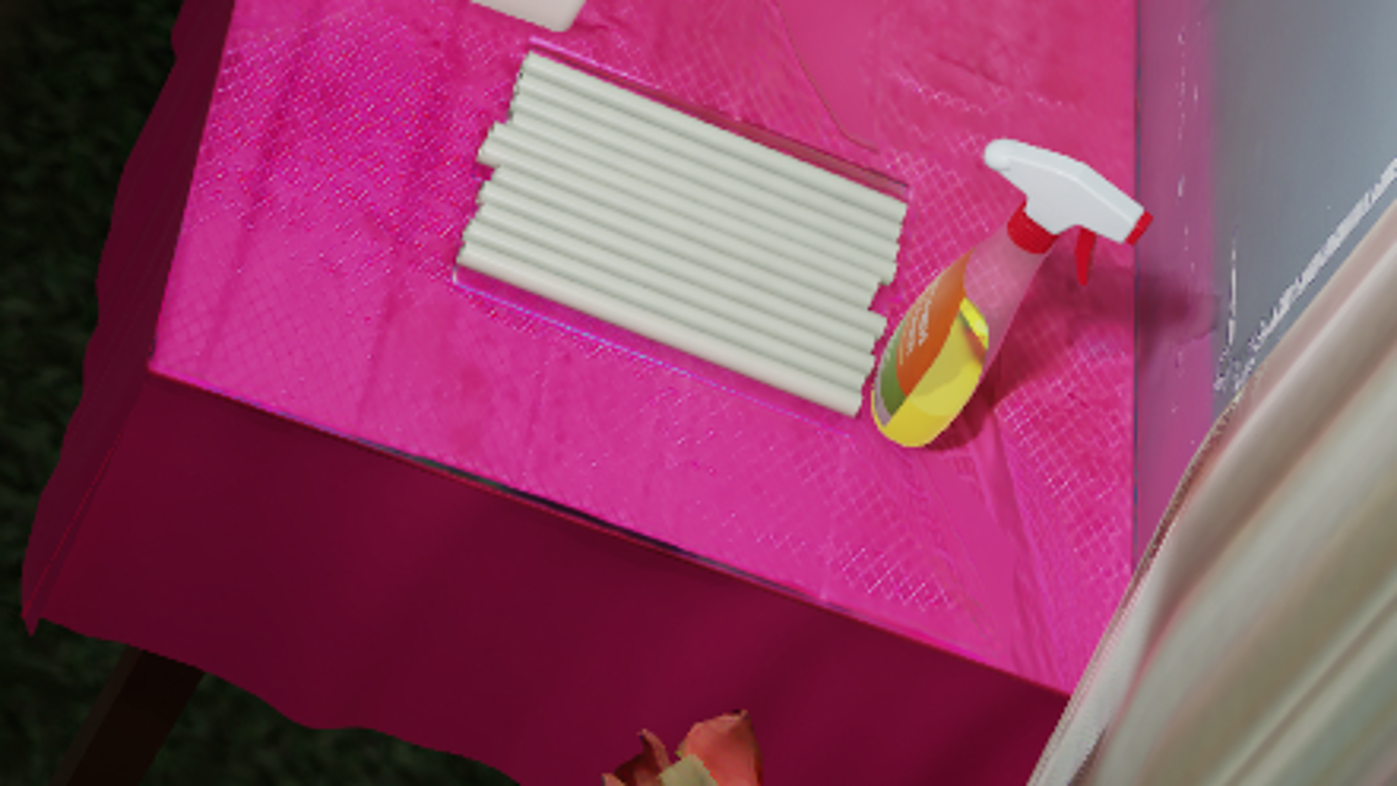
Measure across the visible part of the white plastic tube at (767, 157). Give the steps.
Real size ≈ 28.5 cm
Edge pixels: (523, 60), (905, 213)
Size in pixels = sqrt((905 - 523)^2 + (213 - 60)^2) = 412 px
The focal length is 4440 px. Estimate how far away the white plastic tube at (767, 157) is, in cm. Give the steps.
Depth = focal length * real size / size in pixels = 4440 * 28.5 / 412 = 307.1 cm
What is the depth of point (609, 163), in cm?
297.0
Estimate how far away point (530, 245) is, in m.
2.89
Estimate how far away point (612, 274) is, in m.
2.91
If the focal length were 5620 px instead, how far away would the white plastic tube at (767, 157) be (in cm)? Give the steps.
Depth = focal length * real size / size in pixels = 5620 * 28.5 / 412 = 388.8 cm
